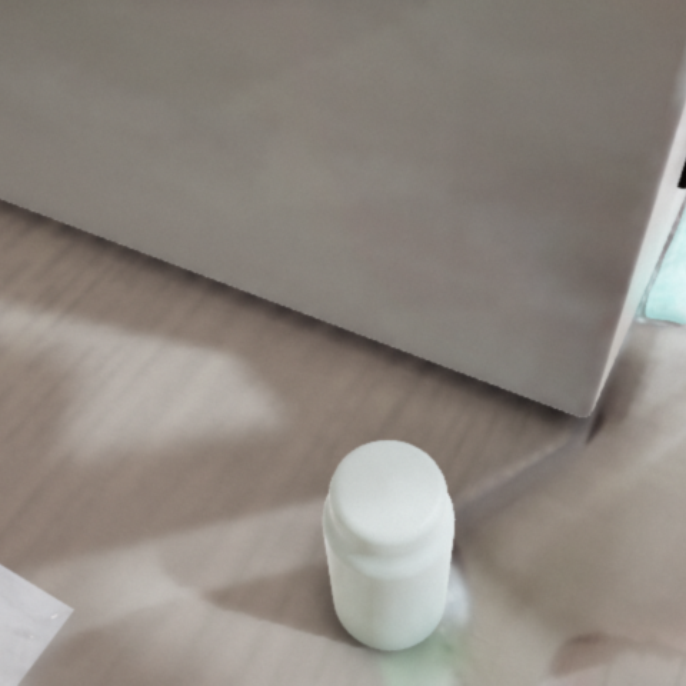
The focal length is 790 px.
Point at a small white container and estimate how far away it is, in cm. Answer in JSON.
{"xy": [412, 518], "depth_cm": 21.9}
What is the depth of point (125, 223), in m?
0.384
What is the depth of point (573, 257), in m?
0.256
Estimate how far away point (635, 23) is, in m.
0.193
